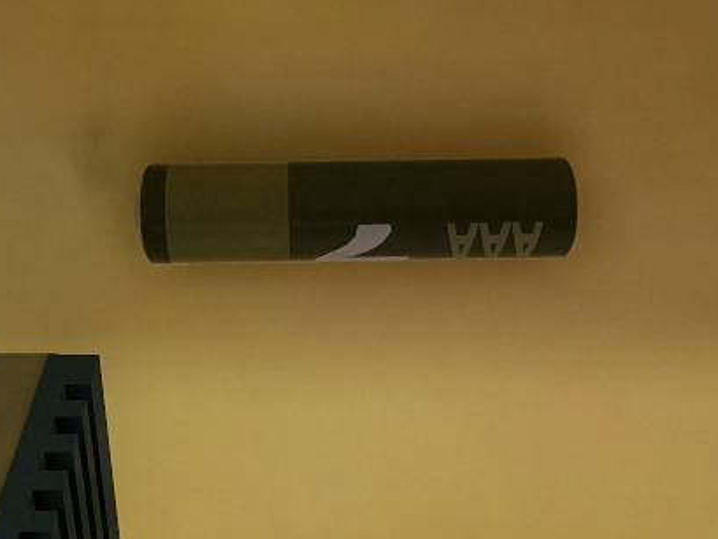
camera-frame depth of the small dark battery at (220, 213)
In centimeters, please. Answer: Approximately 11.8 centimeters
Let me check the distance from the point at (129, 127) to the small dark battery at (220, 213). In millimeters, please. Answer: Approximately 15 millimeters
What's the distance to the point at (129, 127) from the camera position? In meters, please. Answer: Approximately 0.123 meters
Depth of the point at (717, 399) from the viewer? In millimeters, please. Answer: Approximately 144 millimeters
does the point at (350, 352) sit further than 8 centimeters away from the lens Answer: Yes
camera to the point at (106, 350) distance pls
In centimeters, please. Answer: Approximately 13.7 centimeters
